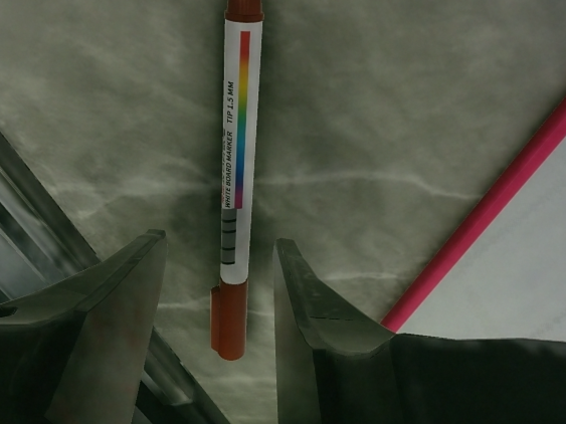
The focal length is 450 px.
Does the surface at (320, 121) lie on the left-hand or right-hand side of the gripper?
Right

Is the surface at (473, 55) leftward or rightward of the gripper?
Right

Distance of the white whiteboard marker located at (247, 73) from the gripper fingertips, in meters?
About 0.051 meters

Could you work out how far sideways the hand has to go to line up with the surface at (241, 100), in meters?
Right by 0.007 meters

find the forward offset of the surface at (241, 100) from the fingertips along the gripper's axis
Answer in meters.
About 0.018 meters

